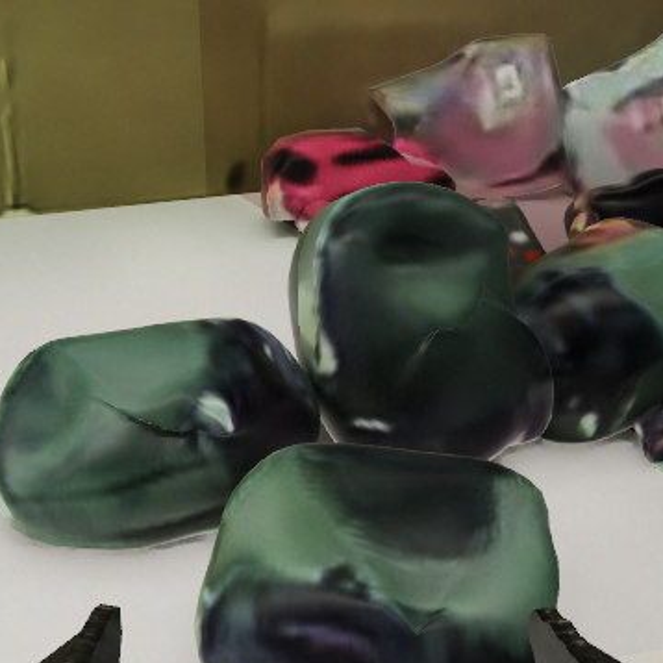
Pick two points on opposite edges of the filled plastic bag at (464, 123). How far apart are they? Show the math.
Real size ~ 24.7 cm
Endpoints: (394, 138), (564, 104)
Size in the image = sqrt((564 - 394)**2 + (138 - 104)**2) = 173 px
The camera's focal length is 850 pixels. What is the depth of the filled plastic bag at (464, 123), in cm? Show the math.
Depth = focal length * real size / size in the image = 850 * 24.7 / 173 = 121.4 cm
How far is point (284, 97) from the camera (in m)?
1.26
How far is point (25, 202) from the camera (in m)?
1.17
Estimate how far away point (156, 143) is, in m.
1.21
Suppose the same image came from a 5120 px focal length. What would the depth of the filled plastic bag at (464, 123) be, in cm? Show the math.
Depth = focal length * real size / size in the image = 5120 * 24.7 / 173 = 731.0 cm
